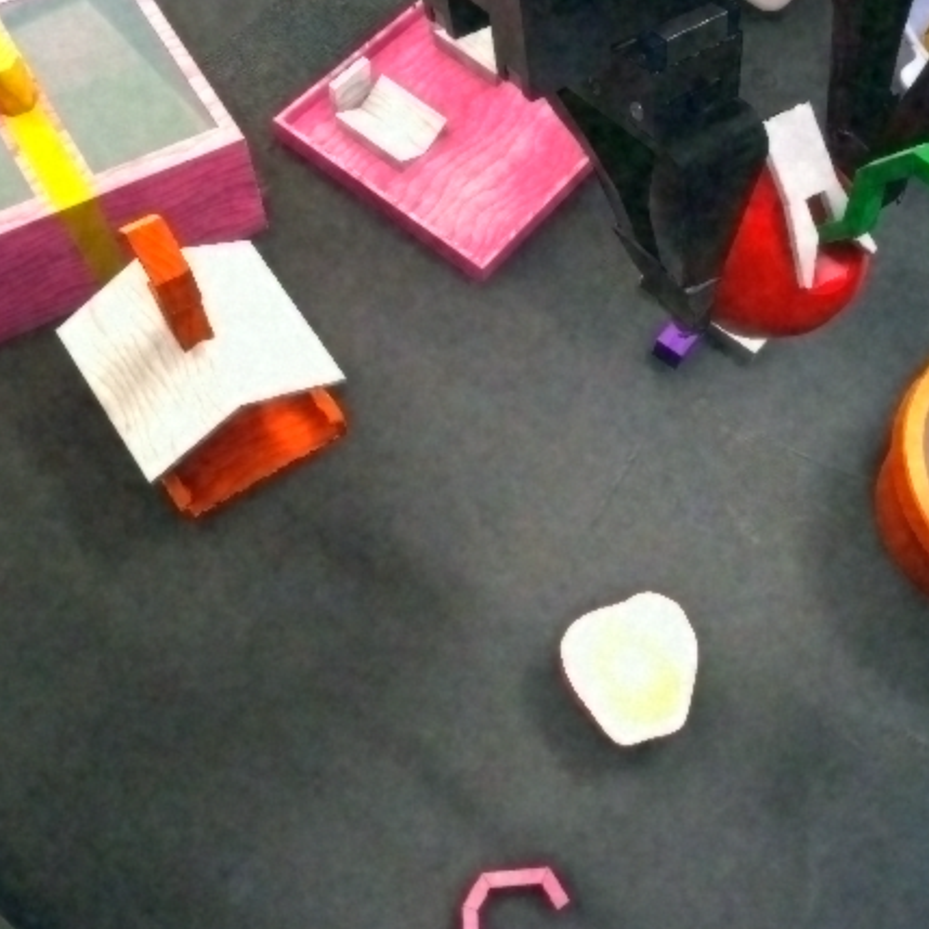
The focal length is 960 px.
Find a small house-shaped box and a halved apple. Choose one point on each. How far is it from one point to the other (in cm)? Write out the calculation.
Small house-shaped box: pixel (185, 395), depth: about 33.6 cm
Halved apple: pixel (655, 668), depth: about 35.8 cm
Offset in the image plane: about 19.4 cm
Depth offset = 35.8 - 33.6 = 2.2 cm
Total distance = sqrt(offset in the image plane^2 + depth offset^2) = sqrt(19.4^2 + 2.2^2) = 19.5 cm
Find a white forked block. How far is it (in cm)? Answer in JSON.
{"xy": [806, 159], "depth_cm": 22.1}
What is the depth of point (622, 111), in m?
0.17
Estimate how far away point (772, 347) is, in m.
0.45
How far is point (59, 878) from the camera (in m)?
0.33
